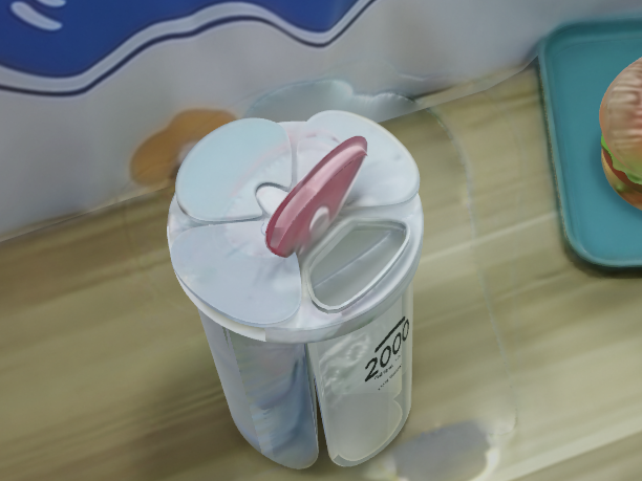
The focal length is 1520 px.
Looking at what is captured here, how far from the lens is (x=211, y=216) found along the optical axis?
78.8 cm

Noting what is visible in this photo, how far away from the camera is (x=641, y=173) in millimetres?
987

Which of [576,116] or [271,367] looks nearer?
[271,367]

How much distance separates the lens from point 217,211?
0.790 m

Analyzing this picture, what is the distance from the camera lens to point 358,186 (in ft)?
2.616

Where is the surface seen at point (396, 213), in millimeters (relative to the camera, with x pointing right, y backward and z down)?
(39, -800, -14)

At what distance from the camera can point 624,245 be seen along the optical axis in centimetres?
100.0

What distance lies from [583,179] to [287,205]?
353mm

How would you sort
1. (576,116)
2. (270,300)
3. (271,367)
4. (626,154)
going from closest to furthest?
(270,300), (271,367), (626,154), (576,116)

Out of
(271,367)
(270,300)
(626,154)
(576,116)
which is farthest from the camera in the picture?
(576,116)

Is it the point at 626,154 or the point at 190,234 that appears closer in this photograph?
the point at 190,234

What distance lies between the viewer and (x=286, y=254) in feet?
2.528

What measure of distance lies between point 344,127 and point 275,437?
0.626ft

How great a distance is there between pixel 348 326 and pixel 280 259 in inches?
1.91

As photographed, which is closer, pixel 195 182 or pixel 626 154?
pixel 195 182

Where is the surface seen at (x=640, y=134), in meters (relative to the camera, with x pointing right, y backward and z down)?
(0.203, -0.968, -0.067)

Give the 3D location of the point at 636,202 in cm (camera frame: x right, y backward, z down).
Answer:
(20.9, -100.9, -2.5)

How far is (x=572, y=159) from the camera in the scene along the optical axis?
1.041 meters

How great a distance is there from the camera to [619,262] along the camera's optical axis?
0.979 metres

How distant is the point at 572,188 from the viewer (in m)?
1.028

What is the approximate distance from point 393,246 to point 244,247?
9.0cm

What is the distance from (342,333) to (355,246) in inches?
2.57

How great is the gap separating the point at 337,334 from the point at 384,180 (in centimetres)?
8.7
